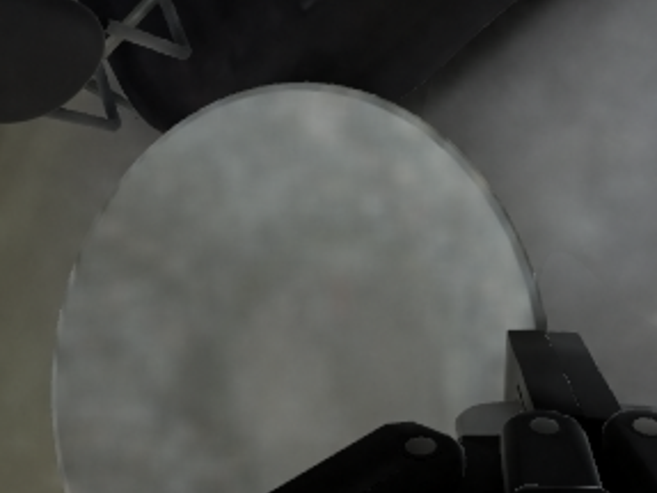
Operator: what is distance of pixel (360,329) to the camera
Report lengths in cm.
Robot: about 21.8 centimeters
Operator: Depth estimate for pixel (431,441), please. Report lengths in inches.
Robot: about 4.6 inches
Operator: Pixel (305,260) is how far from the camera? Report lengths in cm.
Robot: about 23.0 centimeters
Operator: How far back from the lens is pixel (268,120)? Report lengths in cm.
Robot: about 21.1 centimeters
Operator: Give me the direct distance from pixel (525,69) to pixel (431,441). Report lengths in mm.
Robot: about 160 millimeters
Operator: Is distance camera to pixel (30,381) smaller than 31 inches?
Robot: yes
